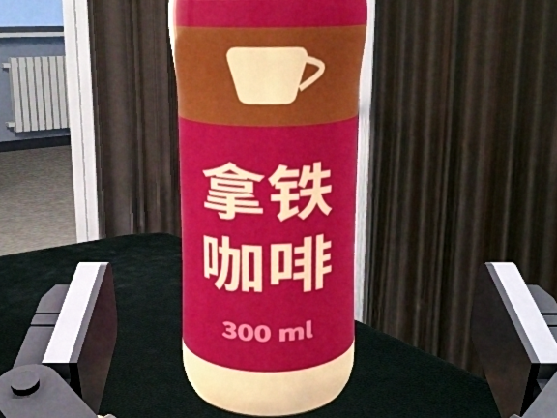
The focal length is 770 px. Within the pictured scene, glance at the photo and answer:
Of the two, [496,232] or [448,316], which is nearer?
[496,232]

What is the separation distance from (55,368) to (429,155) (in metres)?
1.115

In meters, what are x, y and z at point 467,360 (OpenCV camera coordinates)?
(0.300, 0.240, 1.228)

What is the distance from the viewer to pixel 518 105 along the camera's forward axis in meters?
1.092

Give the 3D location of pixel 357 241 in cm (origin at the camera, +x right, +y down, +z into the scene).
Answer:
(13.7, 5.6, 133.9)

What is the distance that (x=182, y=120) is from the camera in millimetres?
225

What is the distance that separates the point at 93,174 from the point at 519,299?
1.213 meters

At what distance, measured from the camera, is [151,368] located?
0.671m

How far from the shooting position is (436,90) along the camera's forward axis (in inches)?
46.70

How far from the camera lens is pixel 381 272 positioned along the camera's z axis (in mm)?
1328

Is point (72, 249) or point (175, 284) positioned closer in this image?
point (175, 284)

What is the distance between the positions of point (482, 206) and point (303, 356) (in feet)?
3.223

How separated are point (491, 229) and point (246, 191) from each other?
1000 mm

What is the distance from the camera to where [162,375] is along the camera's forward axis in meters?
0.657

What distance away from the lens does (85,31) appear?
1.257 meters

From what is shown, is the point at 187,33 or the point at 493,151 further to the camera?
the point at 493,151

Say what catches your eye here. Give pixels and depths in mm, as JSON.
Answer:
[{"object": "magenta latte bottle", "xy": [268, 327], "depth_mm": 225}]

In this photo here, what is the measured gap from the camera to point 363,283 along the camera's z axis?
1.355 m
